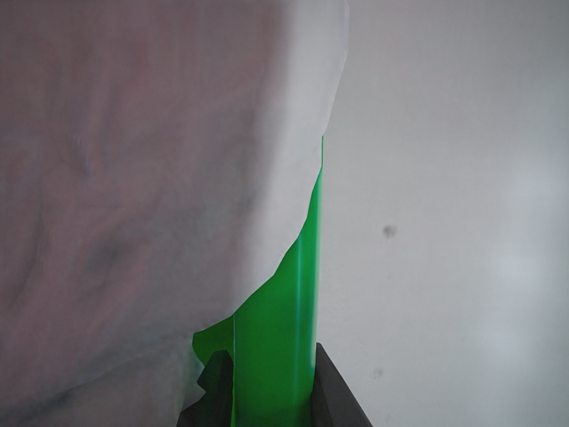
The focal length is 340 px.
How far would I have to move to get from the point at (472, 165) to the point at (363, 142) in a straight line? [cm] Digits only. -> 4.9
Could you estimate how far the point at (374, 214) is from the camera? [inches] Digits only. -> 6.4
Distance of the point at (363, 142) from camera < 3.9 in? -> no
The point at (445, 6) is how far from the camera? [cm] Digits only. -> 14.0
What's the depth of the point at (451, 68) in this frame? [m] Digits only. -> 0.144
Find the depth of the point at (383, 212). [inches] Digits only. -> 6.4
